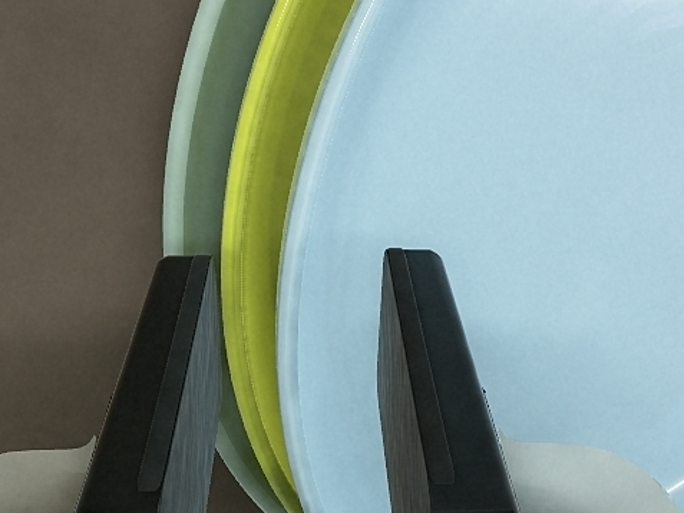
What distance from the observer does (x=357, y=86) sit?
105 mm

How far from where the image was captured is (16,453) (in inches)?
2.41

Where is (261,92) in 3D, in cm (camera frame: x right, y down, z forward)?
(-1.0, -2.1, 9.5)

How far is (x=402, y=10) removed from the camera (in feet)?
0.346

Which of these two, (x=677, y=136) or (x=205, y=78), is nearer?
(x=205, y=78)

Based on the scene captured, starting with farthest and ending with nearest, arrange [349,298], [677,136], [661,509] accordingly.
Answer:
1. [677,136]
2. [349,298]
3. [661,509]

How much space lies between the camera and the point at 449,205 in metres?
0.126

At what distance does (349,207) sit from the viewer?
0.115 m

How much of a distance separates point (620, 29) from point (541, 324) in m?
0.056

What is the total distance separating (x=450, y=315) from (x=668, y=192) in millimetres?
98

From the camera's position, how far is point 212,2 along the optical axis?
0.095 metres

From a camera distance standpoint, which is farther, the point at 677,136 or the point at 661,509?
the point at 677,136

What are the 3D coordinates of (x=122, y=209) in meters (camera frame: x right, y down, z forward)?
(-0.039, -0.008, 0.133)

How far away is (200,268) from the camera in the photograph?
8.0 cm

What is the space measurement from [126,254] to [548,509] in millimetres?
98

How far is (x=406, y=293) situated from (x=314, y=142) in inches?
0.85

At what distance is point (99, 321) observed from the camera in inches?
5.50

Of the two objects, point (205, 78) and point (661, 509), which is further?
point (205, 78)

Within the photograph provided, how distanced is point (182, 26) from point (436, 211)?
0.053m

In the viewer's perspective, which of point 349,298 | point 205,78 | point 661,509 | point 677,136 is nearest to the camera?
point 661,509

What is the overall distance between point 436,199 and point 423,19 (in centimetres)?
3.0

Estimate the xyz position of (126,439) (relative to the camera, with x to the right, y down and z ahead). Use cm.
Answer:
(-1.7, 1.4, 5.9)

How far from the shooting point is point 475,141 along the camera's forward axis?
0.124 m
